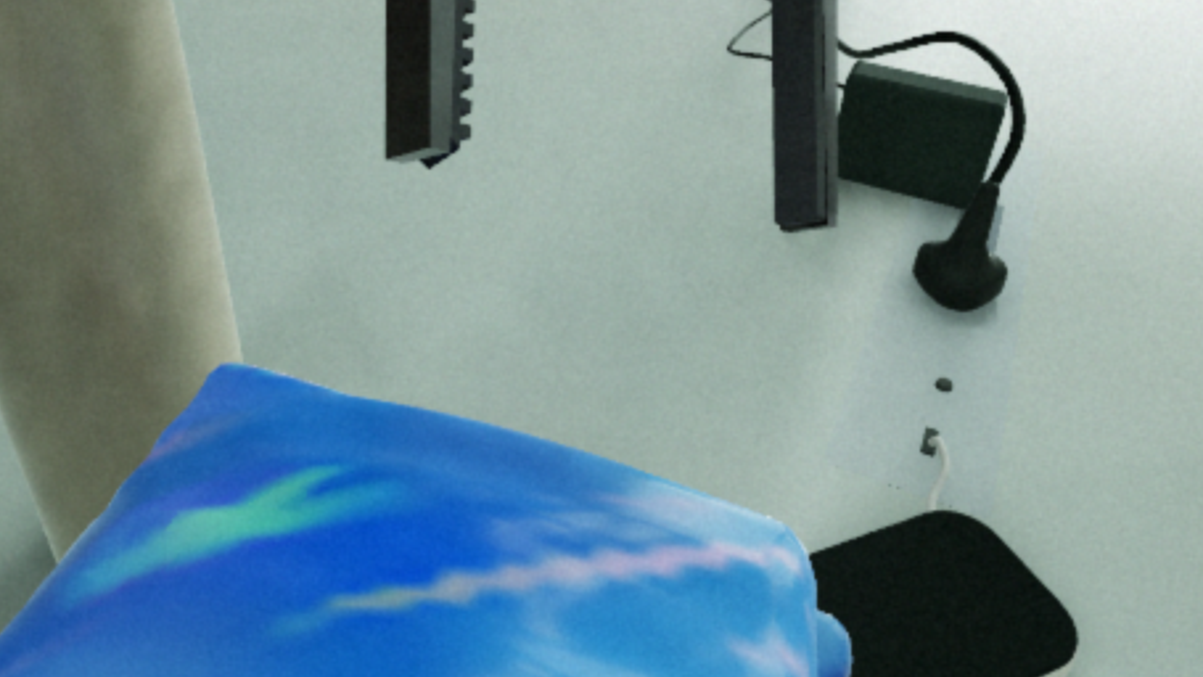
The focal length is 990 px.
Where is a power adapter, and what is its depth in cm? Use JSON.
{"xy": [910, 144], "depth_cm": 49.3}
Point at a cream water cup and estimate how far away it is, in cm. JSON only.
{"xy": [91, 329], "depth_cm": 23.5}
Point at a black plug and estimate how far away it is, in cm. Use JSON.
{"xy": [950, 263], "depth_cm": 43.0}
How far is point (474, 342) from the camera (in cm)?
40.1
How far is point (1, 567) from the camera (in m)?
0.304
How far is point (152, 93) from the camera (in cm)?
22.1
